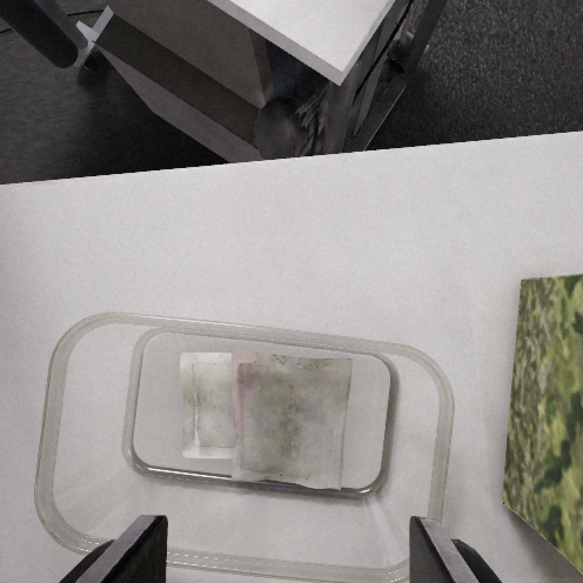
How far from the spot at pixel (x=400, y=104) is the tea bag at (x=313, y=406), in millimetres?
1172mm.

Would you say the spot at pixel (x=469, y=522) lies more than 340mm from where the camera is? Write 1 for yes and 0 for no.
0

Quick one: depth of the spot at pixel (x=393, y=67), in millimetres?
1092mm.

